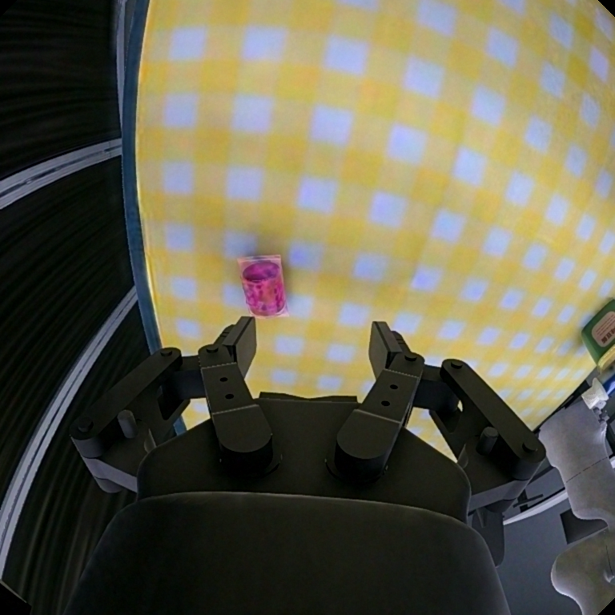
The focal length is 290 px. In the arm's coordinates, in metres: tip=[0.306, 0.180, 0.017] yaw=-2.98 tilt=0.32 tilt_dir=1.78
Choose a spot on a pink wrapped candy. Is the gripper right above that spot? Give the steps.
Pink wrapped candy: at (268, 294)
Where the gripper would land: (315, 250)
Error right in the image ≈ -0.035 m
Error up in the image ≈ -0.024 m
Image right, in the arm's axes = (cos(yaw), sin(yaw)) = (cos(-2.98), sin(-2.98)) = (-0.987, -0.161)
Image up, in the arm's axes = (-sin(yaw), cos(yaw)) = (0.161, -0.987)
Move = error right × image right + error up × image up = -0.035 × (-0.987, -0.161) + (-0.024) × (0.161, -0.987) = (0.031, 0.029) m
Target = tip + move = (0.306, 0.180) + (0.031, 0.029) = (0.337, 0.209) m
Distance to move = √(0.031² + 0.029²) = 0.042 m
Lined up (within 0.02 m)? 0.042 ≥ 0.02, so no
